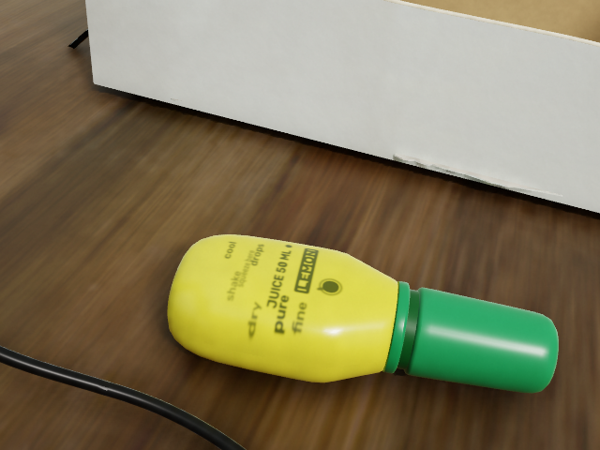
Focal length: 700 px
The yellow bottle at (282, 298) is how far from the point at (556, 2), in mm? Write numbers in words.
two hundred eighty-three millimetres
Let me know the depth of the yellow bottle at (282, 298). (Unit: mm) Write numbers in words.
one hundred seventy millimetres
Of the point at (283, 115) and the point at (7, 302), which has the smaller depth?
the point at (7, 302)
